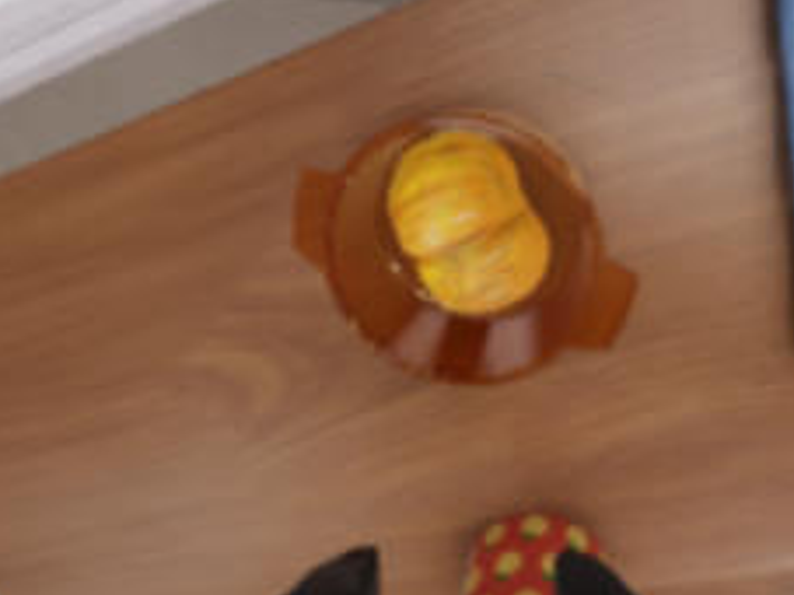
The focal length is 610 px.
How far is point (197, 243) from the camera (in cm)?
23.7
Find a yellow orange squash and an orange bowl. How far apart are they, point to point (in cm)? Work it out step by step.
Yellow orange squash: at (473, 236), depth: about 18.7 cm
Orange bowl: at (557, 313), depth: about 20.2 cm
Difference in the image plane: about 3.7 cm
Depth difference = 20.2 - 18.7 = 1.5 cm
Straight-line distance = sqrt(difference in the image plane^2 + depth difference^2) = sqrt(3.7^2 + 1.5^2) = 4.0 cm
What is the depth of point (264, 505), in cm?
29.0
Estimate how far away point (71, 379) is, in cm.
27.4
